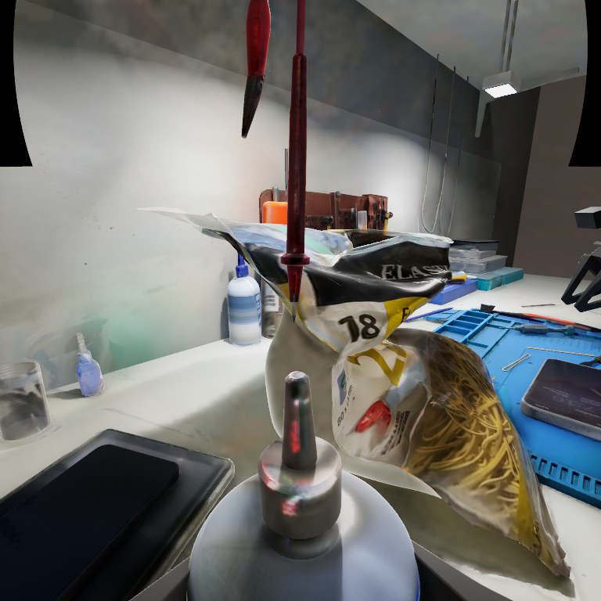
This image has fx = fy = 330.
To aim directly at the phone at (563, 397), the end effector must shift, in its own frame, down.
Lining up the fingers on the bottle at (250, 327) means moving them 7.4 centimeters left and 4.1 centimeters up.
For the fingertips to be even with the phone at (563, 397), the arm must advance 22.9 centimeters.
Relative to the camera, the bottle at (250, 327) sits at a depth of 48.8 centimeters.
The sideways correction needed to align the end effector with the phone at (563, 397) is 25.7 centimeters right.
